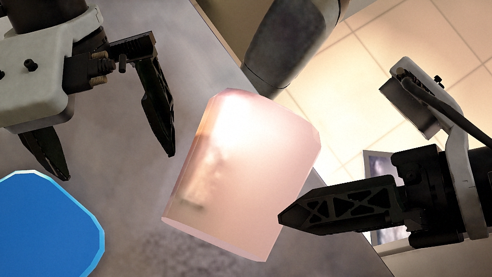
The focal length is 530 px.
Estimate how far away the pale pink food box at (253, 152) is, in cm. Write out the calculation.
Actual size ≈ 12.6 cm
Endpoints: (213, 244), (275, 102)
Size in the image = √((275 - 213)² + (244 - 102)²) = 155 px
Depth = focal length × actual size / size in the image = 530 × 12.6 / 155 = 43.1 cm
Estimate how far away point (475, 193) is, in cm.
30.1
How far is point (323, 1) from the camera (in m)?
0.724
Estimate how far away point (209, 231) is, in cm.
39.8
